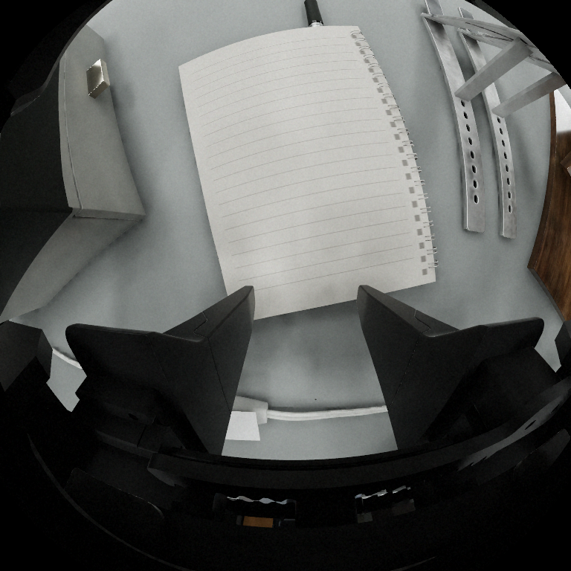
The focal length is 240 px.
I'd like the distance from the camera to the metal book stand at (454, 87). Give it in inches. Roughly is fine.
4 inches.

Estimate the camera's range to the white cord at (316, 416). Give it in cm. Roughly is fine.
Estimated at 16 centimeters.

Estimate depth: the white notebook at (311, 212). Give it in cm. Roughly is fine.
13 centimeters.

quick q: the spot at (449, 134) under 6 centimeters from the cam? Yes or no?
no

